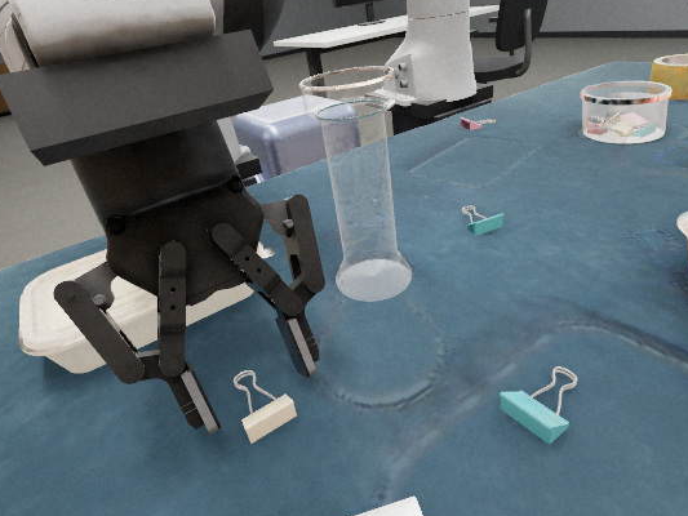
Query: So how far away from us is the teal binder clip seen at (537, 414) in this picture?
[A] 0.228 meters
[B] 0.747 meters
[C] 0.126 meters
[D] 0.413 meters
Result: A
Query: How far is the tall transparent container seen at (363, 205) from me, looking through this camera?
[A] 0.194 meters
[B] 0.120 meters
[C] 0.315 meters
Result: C
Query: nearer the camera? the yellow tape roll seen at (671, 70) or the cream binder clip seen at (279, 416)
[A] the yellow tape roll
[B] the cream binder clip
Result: B
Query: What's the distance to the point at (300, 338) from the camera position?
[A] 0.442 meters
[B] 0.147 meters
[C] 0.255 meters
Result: C
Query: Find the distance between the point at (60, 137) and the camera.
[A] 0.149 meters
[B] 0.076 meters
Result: A
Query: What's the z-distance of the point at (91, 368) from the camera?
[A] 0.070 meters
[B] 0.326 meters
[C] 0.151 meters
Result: B
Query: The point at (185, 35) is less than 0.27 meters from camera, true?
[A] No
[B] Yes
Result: B
